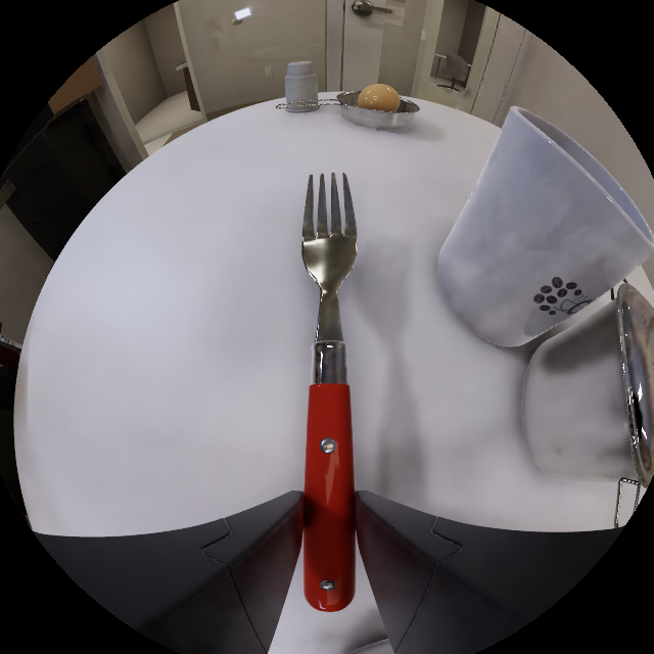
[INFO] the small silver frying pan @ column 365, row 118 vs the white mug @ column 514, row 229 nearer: The white mug
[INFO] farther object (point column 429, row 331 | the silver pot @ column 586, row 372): Point column 429, row 331
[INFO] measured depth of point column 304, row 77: 18.4 centimetres
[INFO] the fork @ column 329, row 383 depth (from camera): 7.6 centimetres
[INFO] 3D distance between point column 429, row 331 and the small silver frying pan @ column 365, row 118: 23.9 centimetres
